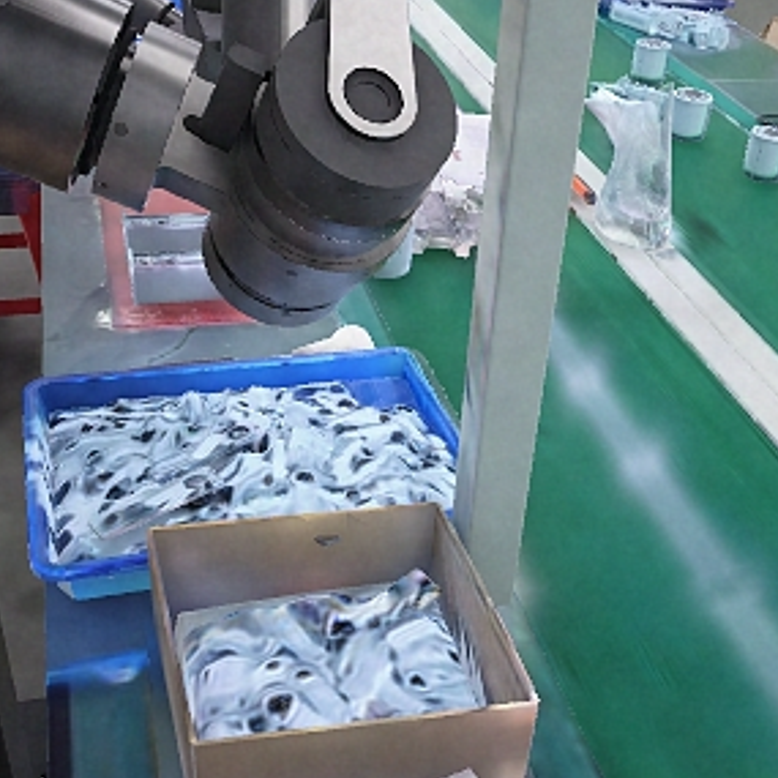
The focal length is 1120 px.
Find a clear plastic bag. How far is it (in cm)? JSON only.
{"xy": [637, 208], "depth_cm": 127.7}
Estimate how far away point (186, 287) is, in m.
1.05
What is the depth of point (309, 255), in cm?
47.2
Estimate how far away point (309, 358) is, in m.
0.94
